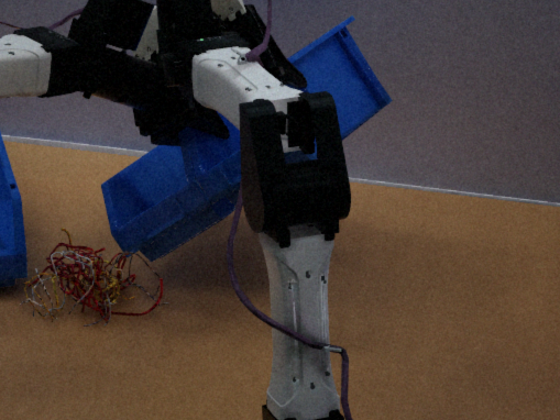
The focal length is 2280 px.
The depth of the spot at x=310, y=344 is 7 feet.
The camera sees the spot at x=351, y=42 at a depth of 9 feet.
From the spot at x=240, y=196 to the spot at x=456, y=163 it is 2 feet.
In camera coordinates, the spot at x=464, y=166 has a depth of 10 feet.
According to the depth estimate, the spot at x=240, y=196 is 8 feet from the camera.
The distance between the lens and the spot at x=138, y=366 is 9 feet.
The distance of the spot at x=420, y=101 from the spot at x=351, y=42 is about 1 foot.
